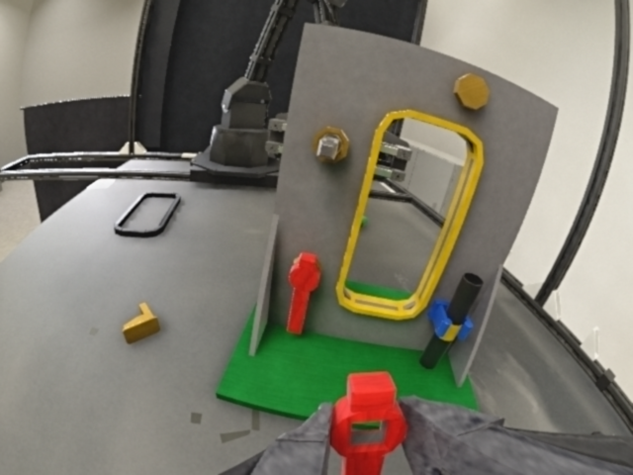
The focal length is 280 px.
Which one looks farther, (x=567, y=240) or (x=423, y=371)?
(x=567, y=240)

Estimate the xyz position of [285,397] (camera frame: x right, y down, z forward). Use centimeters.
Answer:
(-2.1, 10.8, 16.7)

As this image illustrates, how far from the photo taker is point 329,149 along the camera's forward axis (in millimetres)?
134

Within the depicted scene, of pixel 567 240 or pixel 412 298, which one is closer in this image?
pixel 412 298

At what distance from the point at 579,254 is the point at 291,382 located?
154.7 centimetres

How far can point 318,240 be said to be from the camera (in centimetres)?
19.0

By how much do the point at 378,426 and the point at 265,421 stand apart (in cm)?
7.5

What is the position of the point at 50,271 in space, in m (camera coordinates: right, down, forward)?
(-0.300, 0.039, 0.213)

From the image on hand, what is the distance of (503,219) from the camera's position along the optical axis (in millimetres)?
165

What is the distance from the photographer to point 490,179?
156 millimetres

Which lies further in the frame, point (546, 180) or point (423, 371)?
point (546, 180)

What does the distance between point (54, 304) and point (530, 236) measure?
1.857 m

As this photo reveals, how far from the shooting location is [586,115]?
0.858 metres

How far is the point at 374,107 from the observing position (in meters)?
0.148

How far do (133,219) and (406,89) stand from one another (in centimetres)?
39.3

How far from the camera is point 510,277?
0.366 metres

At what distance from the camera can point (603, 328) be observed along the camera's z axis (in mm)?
758
